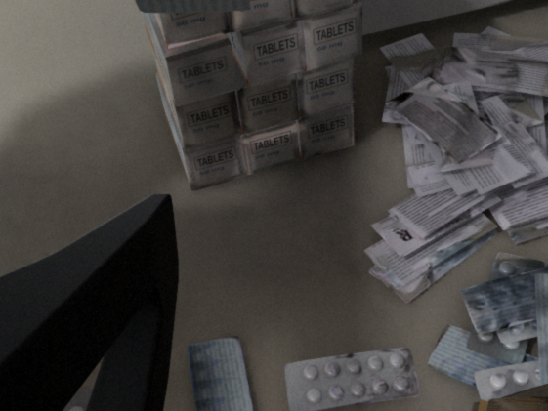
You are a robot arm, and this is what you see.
Depth estimate for the spot at pixel (165,255), please. Answer in a sentence. -> It's about 12.8 centimetres away.
Between the heaped blister pack at (480,299) and the medicine carton at (213,74), what's the distance? Tell me briefly. -> About 22.0 centimetres.
I'd like the distance from the camera to the medicine carton at (213,74). Tell me briefly. -> Maybe 59.5 centimetres.
I'd like the distance from the camera to the loose blister pack at (343,383). Answer in a sentence. -> That's 56.4 centimetres.
